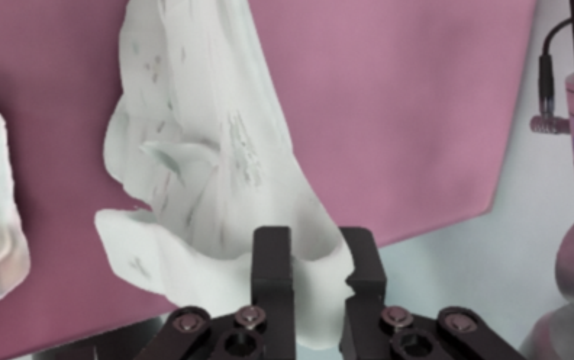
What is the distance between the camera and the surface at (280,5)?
approx. 34.7 cm
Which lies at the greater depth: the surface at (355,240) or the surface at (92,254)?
the surface at (92,254)
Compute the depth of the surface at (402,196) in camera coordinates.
approx. 47.5 cm
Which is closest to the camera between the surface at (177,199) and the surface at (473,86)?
the surface at (177,199)
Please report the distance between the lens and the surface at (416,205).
approx. 48.9 cm
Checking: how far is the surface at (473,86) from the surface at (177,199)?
approx. 33.0 cm
